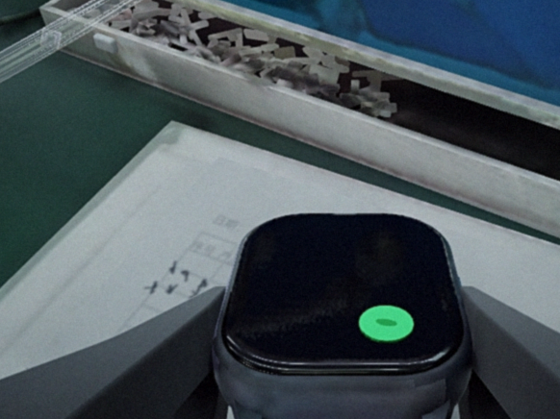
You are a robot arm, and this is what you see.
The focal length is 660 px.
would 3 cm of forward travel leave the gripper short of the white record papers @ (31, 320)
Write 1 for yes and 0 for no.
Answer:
1
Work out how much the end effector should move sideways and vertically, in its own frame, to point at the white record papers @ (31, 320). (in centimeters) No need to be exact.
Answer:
left: 8 cm; down: 3 cm
